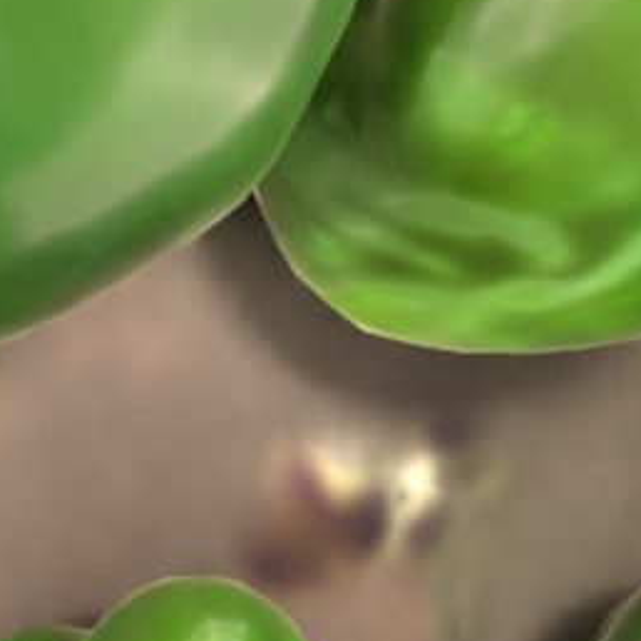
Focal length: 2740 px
Can you tell how far the spot at pixel 475,234 is from the camera? Tell me briefly. The camera is 35 cm from the spot at pixel 475,234.
Give me the range from the camera to the spot at pixel 445,125. Tell me briefly. Close to 34 cm.
Which is closer: the spot at pixel 334,175, the spot at pixel 289,80? Tell me briefly. The spot at pixel 289,80 is closer.
What's the distance from my viewpoint to the spot at pixel 537,232? Tell me briefly. Approximately 34 cm.
What's the z-distance of the spot at pixel 361,108 from the camera? Tell me briefly. The spot at pixel 361,108 sits about 35 cm away.
how far is the spot at pixel 475,234 from the spot at pixel 445,125 in real life
Tell me briefly. My estimate is 2 cm.
Compute the norm of the vector from the spot at pixel 361,108 to the spot at pixel 537,232. Tell me briefly. Roughly 3 cm in a straight line.
